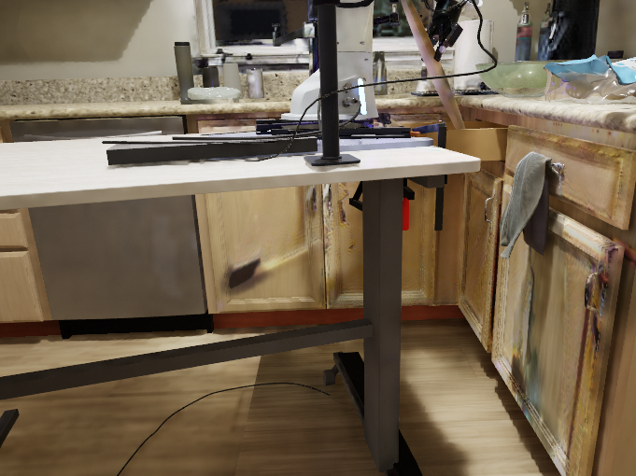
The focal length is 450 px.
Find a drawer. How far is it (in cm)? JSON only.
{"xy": [608, 199], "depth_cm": 79.8}
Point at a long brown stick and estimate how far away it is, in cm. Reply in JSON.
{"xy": [416, 21], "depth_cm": 121.4}
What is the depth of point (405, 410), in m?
1.380
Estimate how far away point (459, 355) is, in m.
1.648
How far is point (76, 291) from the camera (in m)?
1.713
